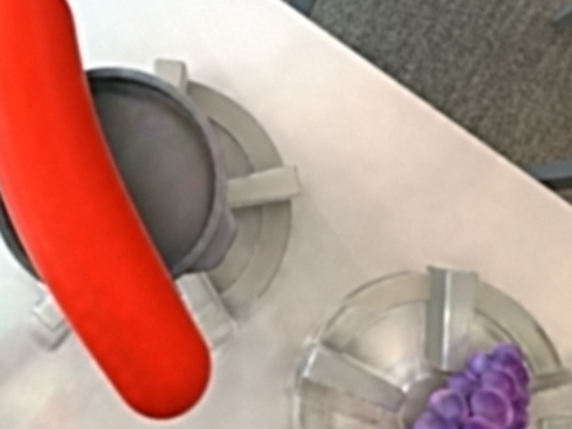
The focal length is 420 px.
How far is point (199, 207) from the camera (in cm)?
11.6
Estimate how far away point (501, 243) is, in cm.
21.2
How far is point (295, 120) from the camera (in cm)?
21.5
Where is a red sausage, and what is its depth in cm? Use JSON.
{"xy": [58, 155], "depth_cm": 8.7}
